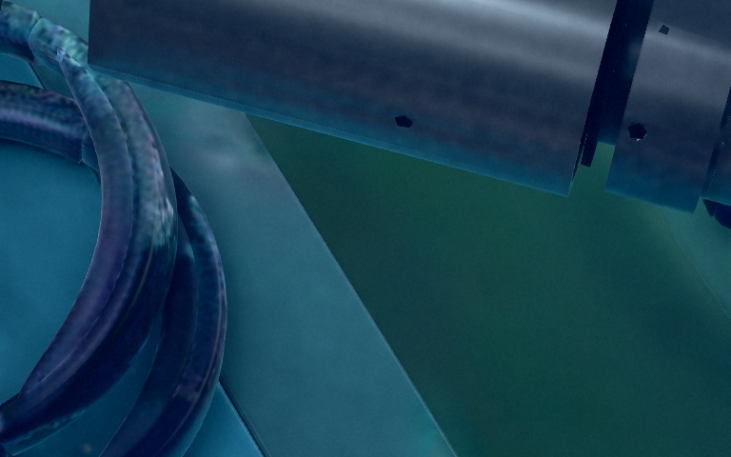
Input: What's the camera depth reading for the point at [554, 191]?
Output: 21.0 inches.
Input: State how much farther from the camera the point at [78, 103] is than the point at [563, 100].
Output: 13.8 inches.
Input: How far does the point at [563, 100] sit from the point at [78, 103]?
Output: 14.7 inches.
